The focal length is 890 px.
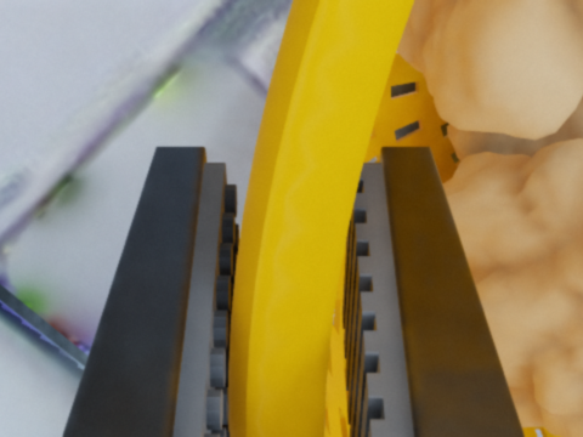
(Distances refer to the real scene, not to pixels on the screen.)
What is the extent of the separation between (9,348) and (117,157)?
0.165ft

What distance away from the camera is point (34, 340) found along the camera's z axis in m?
0.209

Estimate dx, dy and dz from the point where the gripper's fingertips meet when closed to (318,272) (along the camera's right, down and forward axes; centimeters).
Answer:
(0.2, 0.0, -2.2)

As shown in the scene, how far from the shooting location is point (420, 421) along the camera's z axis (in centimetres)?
6.2

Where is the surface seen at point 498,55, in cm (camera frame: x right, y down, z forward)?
(3.1, -2.4, 13.3)

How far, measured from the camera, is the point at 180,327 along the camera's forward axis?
69mm

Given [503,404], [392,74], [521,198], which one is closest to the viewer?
[503,404]

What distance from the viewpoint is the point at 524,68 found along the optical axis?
133 millimetres

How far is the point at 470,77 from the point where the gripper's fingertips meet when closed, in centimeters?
5.8

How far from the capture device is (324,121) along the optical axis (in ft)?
0.211

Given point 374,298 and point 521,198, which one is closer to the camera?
point 374,298

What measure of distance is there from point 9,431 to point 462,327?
162 millimetres

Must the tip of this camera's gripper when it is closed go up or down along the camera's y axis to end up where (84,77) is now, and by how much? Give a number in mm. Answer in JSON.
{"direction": "up", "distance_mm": 35}

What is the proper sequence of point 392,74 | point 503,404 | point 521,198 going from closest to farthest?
point 503,404 → point 521,198 → point 392,74

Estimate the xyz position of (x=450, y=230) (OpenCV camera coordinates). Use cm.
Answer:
(1.4, 0.1, 7.7)

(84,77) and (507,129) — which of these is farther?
(84,77)

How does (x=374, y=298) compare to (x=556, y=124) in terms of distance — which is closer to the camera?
(x=374, y=298)

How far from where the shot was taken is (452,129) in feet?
0.630

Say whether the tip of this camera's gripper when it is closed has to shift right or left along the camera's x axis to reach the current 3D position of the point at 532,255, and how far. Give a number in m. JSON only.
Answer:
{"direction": "right", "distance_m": 0.043}

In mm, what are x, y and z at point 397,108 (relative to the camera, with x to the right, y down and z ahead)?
(23, -24, 193)

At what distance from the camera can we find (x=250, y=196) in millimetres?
68

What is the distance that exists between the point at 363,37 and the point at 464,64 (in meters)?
0.078

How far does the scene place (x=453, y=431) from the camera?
0.062 m

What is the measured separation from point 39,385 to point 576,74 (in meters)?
0.139

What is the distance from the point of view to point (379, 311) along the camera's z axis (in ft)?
0.234

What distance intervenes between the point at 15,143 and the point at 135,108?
2.7cm

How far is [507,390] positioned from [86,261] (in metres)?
0.157
